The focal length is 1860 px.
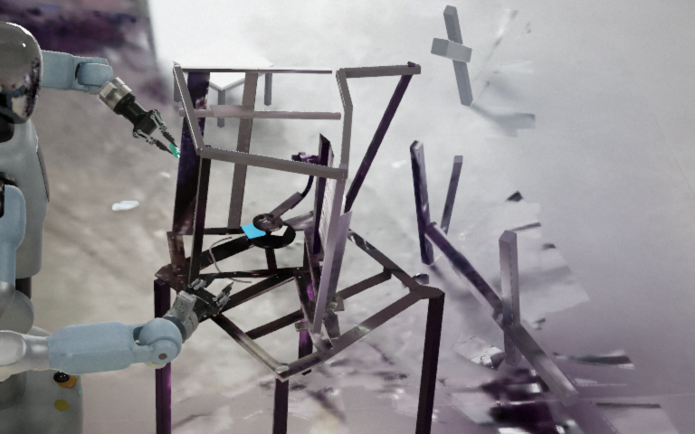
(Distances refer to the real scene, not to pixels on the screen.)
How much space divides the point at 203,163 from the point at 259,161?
0.134 m

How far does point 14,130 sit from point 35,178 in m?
0.120

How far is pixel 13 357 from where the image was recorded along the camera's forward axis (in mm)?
3948

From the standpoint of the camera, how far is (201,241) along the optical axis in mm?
4308

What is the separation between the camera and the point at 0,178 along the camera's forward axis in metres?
4.165

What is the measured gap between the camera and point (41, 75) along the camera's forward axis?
4175 millimetres

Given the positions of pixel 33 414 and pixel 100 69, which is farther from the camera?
pixel 100 69

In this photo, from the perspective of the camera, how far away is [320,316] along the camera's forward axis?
438.2 cm

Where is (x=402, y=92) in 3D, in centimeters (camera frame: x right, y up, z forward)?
(13.5, 30.6, 457.6)

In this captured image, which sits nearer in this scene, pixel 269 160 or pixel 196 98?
pixel 269 160

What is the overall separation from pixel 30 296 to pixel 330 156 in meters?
0.801

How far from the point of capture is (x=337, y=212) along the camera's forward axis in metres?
4.195

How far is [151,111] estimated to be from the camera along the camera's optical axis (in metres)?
4.859

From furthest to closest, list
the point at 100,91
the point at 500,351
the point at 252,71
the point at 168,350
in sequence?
the point at 500,351 > the point at 100,91 > the point at 252,71 > the point at 168,350

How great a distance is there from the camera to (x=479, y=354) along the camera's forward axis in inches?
206.78

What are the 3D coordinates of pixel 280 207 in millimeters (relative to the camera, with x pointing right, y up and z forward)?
(-167, 24, 4674)

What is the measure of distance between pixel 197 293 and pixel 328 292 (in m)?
0.347
